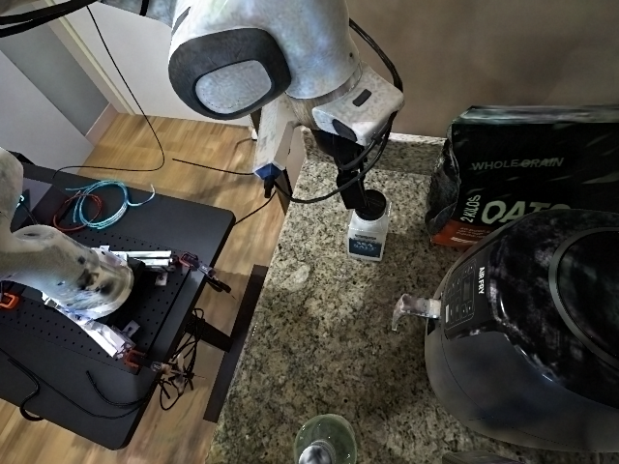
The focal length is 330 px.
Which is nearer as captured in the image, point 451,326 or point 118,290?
point 451,326

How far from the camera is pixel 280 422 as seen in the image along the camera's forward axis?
22.85 inches

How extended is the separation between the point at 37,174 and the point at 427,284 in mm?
1248

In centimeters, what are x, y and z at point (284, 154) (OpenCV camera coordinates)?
(-2.9, -9.2, 39.2)

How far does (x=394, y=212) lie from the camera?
0.753 meters

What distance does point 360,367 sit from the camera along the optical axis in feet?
1.994

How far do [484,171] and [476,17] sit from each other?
0.225 m

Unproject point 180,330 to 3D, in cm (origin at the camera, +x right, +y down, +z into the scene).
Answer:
(-31.0, 23.6, 80.2)

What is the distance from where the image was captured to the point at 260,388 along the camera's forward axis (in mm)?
610

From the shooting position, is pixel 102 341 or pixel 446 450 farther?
pixel 102 341

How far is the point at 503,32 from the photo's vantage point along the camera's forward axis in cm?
49.8

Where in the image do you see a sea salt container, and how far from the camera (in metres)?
[361, 240], 0.630 metres

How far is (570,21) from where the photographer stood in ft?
1.528

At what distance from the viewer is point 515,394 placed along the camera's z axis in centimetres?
34.4

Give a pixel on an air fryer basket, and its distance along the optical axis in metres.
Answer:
(416, 304), 0.488 metres

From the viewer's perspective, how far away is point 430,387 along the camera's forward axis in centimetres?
58.0

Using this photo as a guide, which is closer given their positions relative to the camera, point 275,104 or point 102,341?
point 275,104

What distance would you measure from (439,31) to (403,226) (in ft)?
1.210

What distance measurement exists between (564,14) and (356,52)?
350 millimetres
